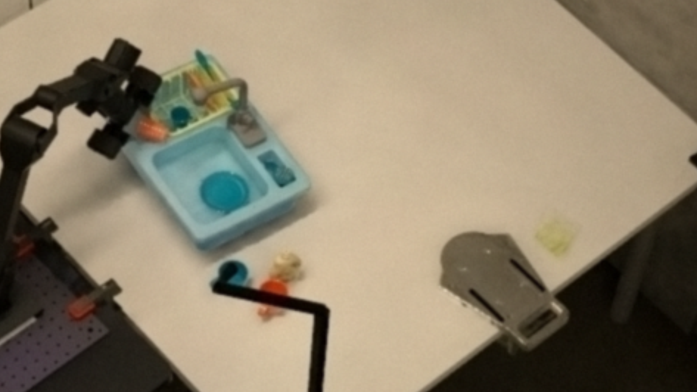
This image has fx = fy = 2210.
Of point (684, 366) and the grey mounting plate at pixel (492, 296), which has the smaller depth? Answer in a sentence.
I'd say the grey mounting plate at pixel (492, 296).

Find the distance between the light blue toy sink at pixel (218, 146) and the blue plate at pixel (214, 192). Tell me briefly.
About 0.4 feet, straight-line.

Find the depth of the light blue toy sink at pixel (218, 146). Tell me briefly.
Roughly 14.6 feet from the viewpoint.

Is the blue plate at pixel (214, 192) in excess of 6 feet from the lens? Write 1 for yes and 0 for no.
1

